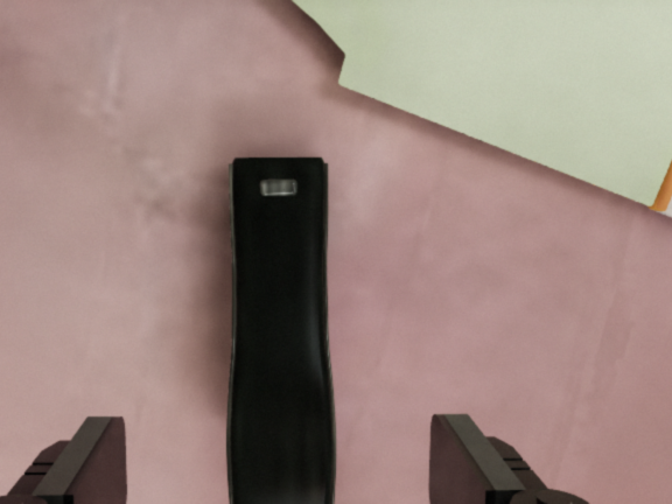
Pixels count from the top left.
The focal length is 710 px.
### How far off is the black stapler at column 275, row 455 from whoever took this picture (metres)? A rough figure will do.
0.20 m

### Which is closer: the spot at column 239, row 448, the spot at column 455, row 468?
The spot at column 455, row 468

### Which is closer to the camera if you compare the spot at column 240, row 481 and the spot at column 497, row 76?
The spot at column 240, row 481

### Where along the depth axis is the spot at column 268, row 195, counting from the camera (metres)? A rough figure will do.
0.21 m

### Tell me how far into the scene the spot at column 314, row 329 sits, measured from the camera. Answer in metres. A rough figure will do.
0.20 m

### What depth does the camera see the spot at column 505, row 35 at (metres)? A rough figure will do.
0.23 m

### what's the real distance the spot at column 314, row 329 to the black stapler at column 275, row 455
Answer in metres. A rough figure will do.
0.04 m

